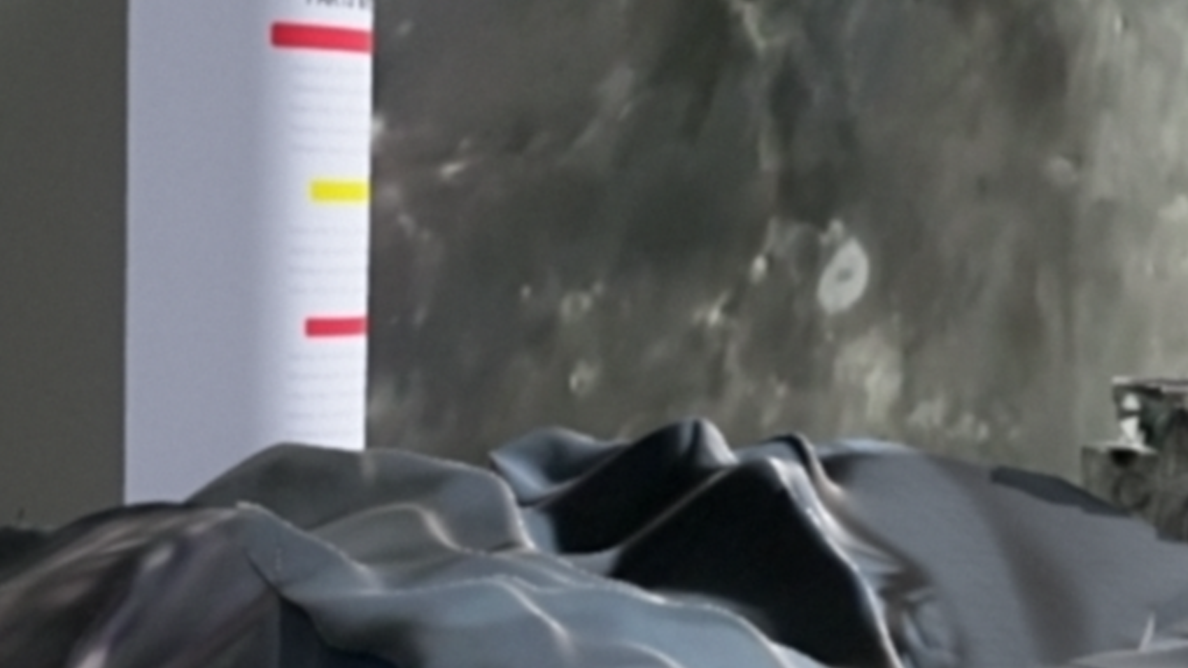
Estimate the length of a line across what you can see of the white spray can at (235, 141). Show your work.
Actual size ≈ 6.6 cm
Endpoints: (128, 141), (367, 143)
Apparent size = sqrt((367 - 128)^2 + (143 - 141)^2) = 239 px
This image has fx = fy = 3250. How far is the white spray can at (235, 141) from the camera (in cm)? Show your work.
Depth = focal length * actual size / apparent size = 3250 * 6.6 / 239 = 89.7 cm
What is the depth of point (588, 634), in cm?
80.4
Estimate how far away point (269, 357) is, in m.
0.904
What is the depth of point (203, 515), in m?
0.826
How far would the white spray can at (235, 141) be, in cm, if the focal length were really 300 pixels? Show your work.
Depth = focal length * actual size / apparent size = 300 * 6.6 / 239 = 8.3 cm
